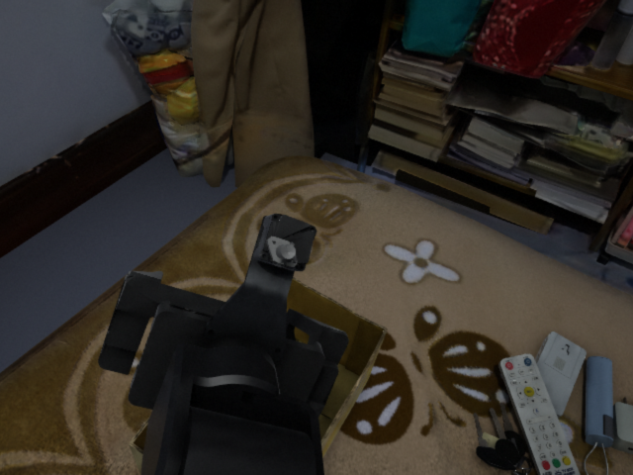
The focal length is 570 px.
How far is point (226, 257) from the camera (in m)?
0.831
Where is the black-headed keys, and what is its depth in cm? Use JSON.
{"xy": [503, 449], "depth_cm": 63.7}
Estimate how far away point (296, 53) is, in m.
1.445
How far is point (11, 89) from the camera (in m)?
1.319
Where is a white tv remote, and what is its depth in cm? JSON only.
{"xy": [531, 390], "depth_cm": 66.1}
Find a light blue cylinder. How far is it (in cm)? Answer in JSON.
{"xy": [593, 392], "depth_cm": 68.5}
